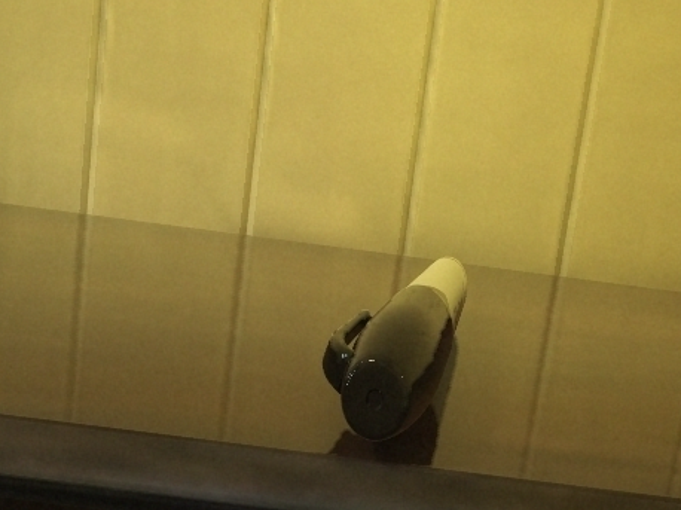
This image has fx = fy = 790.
> Say the depth of the surface at column 70, row 321. I need it in inches. Leave out the unit.
7.6
> Which sits further from the lens, the surface at column 506, row 458 or the surface at column 290, row 168?
surface at column 290, row 168
> Compute the norm of the vector from the surface at column 159, row 131 to the surface at column 567, row 72. I need it in inches. Leave out the unit.
8.3
> Along the viewing direction, how far away is the surface at column 159, row 131 in inches? Leave out the unit.
16.3
> What's the z-distance of the surface at column 567, row 72 from the camera in inches? Leave out the unit.
15.7
